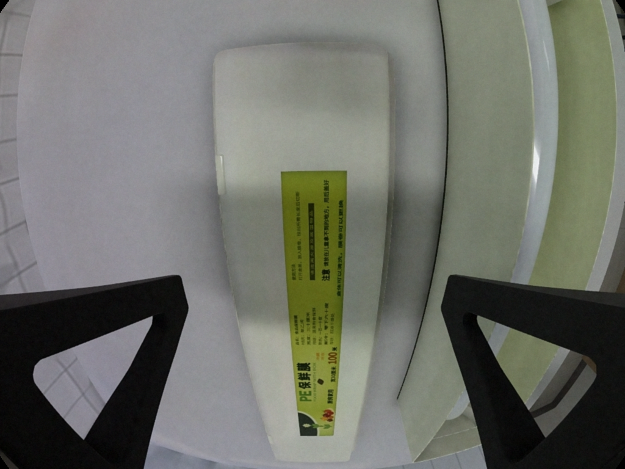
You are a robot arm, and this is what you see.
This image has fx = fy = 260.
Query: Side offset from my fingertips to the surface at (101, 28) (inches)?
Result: left by 5.8 in
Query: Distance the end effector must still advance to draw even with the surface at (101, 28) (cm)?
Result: 7.0 cm
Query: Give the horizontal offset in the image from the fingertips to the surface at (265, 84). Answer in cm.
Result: left by 2.1 cm
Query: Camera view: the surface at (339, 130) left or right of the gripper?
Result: right
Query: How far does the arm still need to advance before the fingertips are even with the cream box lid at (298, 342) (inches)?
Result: 1.6 in
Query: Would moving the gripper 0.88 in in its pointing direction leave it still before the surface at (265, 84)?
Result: yes
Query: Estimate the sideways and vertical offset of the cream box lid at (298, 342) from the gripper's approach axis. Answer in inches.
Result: left by 0.3 in, down by 2.3 in
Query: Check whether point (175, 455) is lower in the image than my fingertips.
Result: yes
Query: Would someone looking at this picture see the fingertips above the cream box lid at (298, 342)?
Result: yes
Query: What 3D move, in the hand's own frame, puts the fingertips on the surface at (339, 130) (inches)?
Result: right by 0.4 in, up by 2.1 in, forward by 1.6 in
